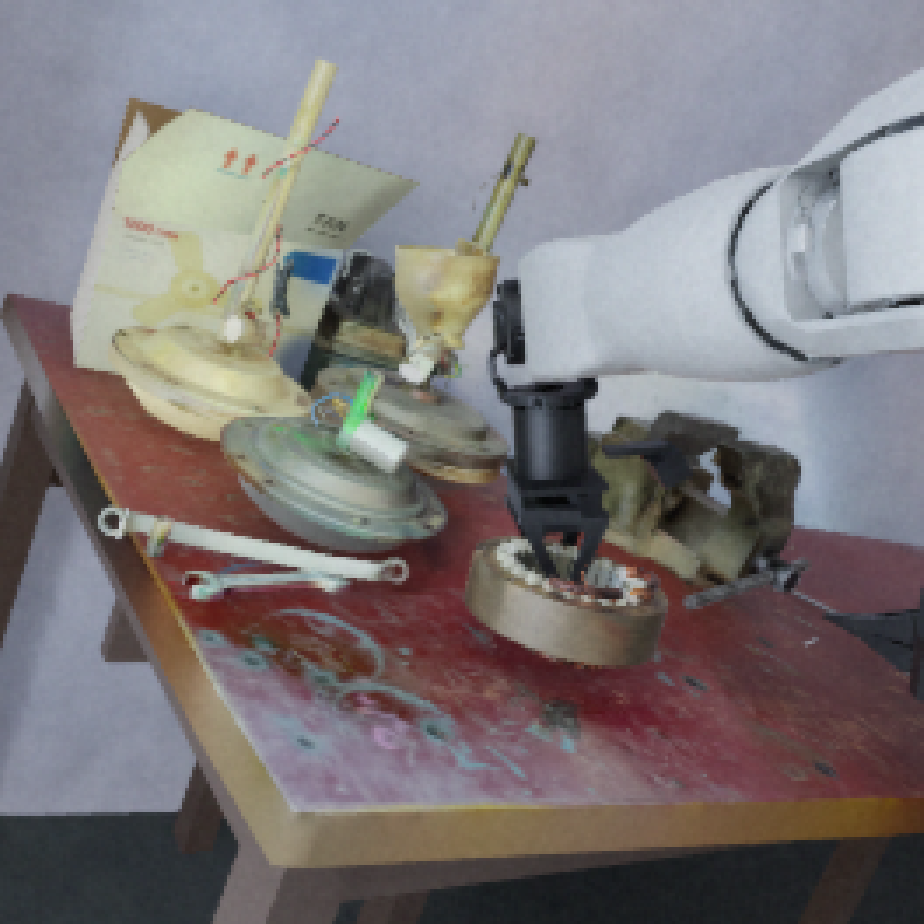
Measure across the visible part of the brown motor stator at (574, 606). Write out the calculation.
Physical span ≈ 13.8 cm
Opposite edges: (469, 577), (661, 631)
Span in pixels = √((661 - 469)² + (631 - 577)²) = 199 px
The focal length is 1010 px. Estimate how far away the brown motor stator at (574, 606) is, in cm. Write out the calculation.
Distance from the camera = focal length · physical span / span in pixels = 1010 · 13.8 / 199 = 70.0 cm
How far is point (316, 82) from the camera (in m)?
0.942
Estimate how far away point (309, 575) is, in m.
0.752
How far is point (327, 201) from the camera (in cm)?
110.6
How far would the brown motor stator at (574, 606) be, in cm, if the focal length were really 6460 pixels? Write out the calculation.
Distance from the camera = focal length · physical span / span in pixels = 6460 · 13.8 / 199 = 448.0 cm
